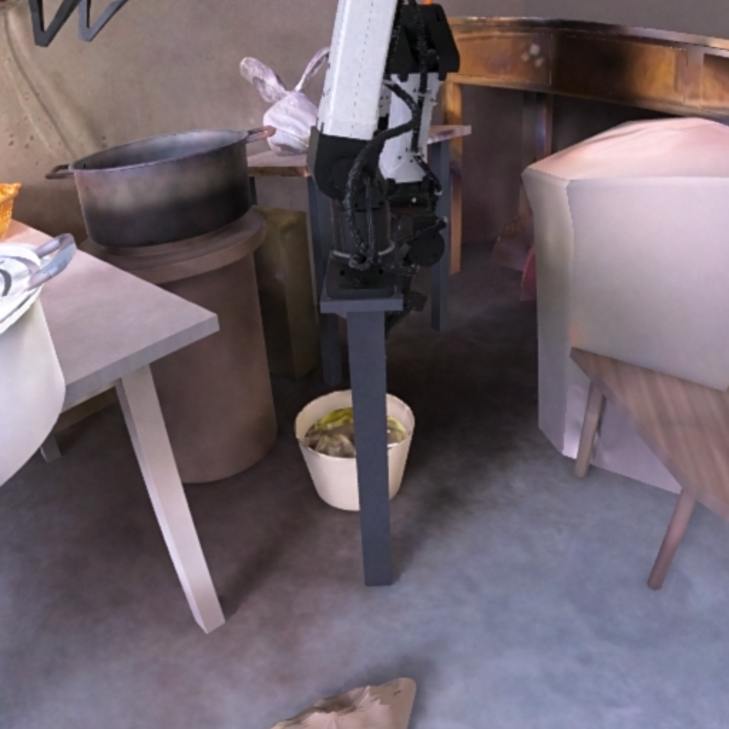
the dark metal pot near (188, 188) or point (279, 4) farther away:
point (279, 4)
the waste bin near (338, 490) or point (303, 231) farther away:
point (303, 231)
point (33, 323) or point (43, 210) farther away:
point (43, 210)
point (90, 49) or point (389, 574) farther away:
point (90, 49)
